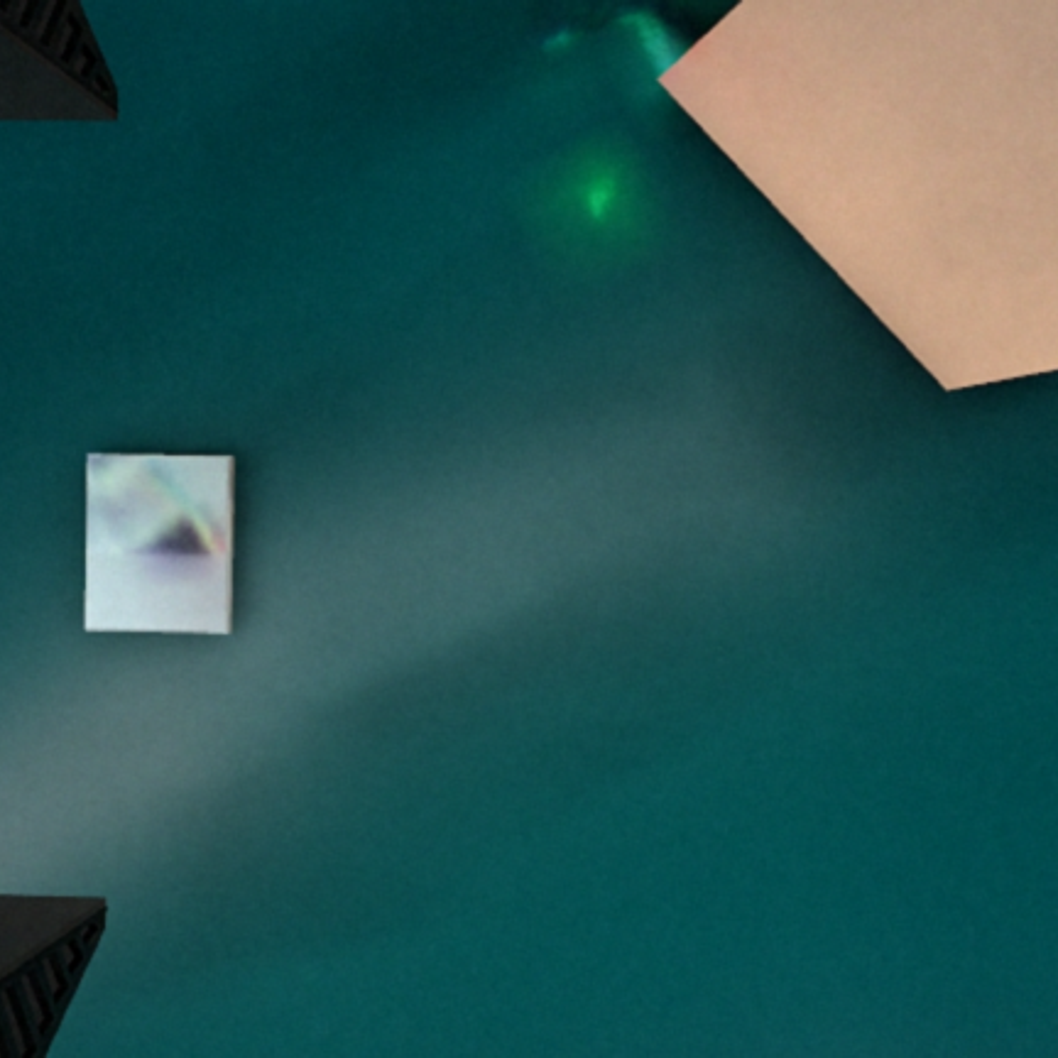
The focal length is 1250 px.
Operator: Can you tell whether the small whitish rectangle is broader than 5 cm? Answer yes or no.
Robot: No
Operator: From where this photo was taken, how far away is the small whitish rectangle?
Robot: About 24 cm.
